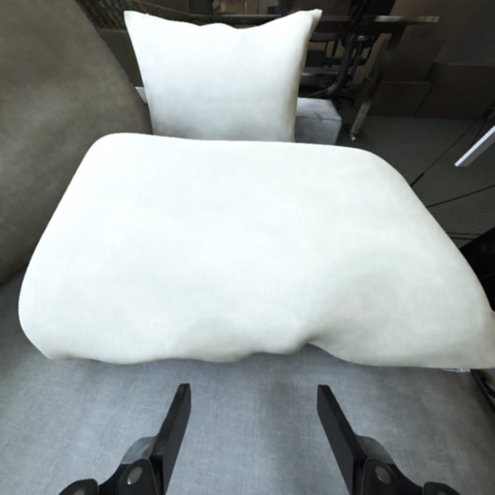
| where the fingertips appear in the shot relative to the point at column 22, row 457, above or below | Above |
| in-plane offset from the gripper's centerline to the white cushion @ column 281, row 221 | Right: 0.9 inches, up: 4.7 inches |
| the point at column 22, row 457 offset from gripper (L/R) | Left: 7.7 inches |
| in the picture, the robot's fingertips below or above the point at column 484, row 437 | Above |
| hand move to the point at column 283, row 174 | Right: 1.2 inches, up: 6.5 inches, forward: 1.9 inches |
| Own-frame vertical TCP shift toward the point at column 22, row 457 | Down |
